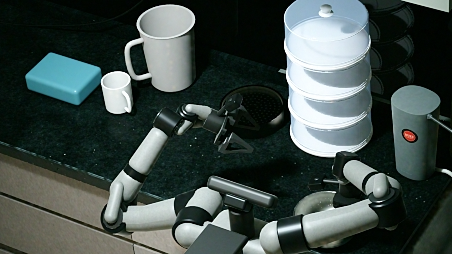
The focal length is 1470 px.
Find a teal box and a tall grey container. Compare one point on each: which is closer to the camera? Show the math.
Teal box: at (62, 71), depth ≈ 450.6 cm
Tall grey container: at (414, 106), depth ≈ 394.2 cm
Comparison: 394.2 < 450.6
Closer to the camera: tall grey container
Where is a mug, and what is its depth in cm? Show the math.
Position in the image: (117, 89)
Edge pixels: (114, 71), (119, 113)
Apparent size = √((119 - 114)² + (113 - 71)²) = 42 px
Real size ≈ 12.9 cm
Distance = focal length × real size / apparent size = 1470 × 12.9 / 42 = 451.5 cm
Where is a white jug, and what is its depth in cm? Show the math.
Position in the image: (162, 23)
Edge pixels: (159, 5), (160, 90)
Apparent size = √((160 - 159)² + (90 - 5)²) = 85 px
Real size ≈ 25.7 cm
Distance = focal length × real size / apparent size = 1470 × 25.7 / 85 = 444.5 cm
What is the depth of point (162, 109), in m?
3.816
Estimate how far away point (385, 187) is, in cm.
338.5
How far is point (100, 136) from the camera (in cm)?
434.8
